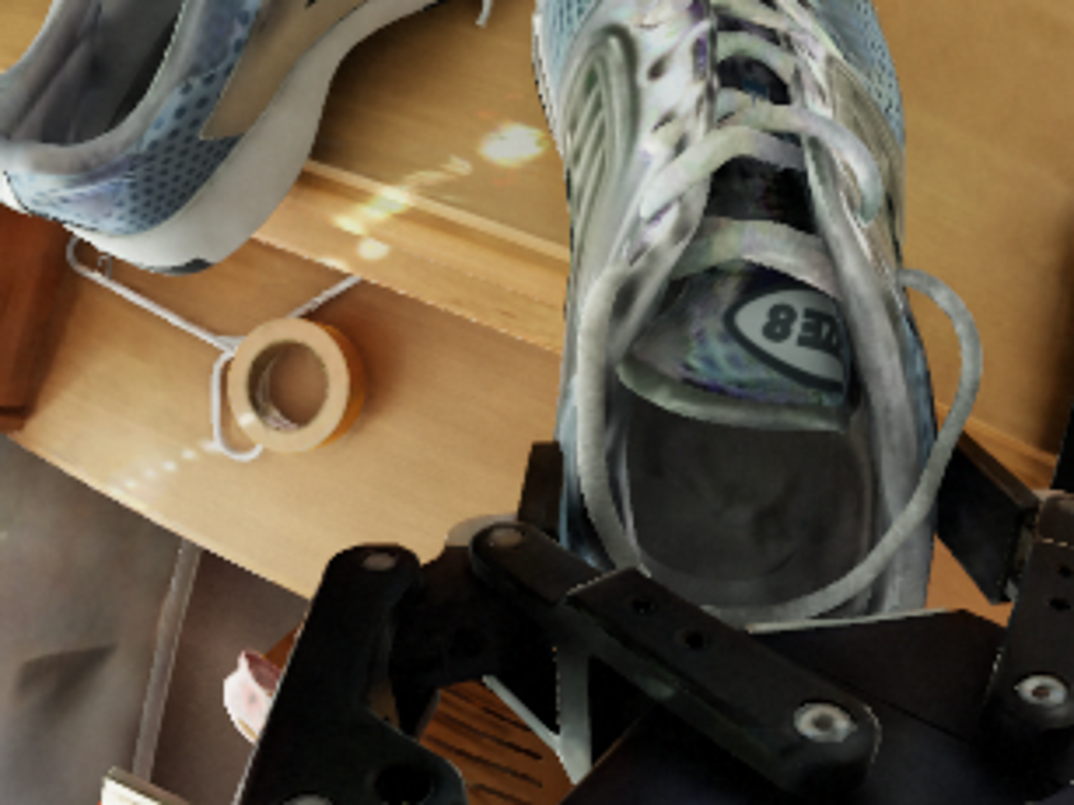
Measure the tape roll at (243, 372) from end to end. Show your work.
Physical span ~ 11.4 cm
Opposite edges: (297, 318), (297, 450)
Apparent span = 450 - 318 = 132 px
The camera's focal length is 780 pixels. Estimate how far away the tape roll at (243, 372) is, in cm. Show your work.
Distance = focal length * physical span / apparent span = 780 * 11.4 / 132 = 67.4 cm
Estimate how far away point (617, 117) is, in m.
0.147
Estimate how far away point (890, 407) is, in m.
0.132
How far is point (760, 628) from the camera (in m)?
0.096
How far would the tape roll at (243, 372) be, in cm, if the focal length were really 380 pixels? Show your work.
Distance = focal length * physical span / apparent span = 380 * 11.4 / 132 = 32.8 cm
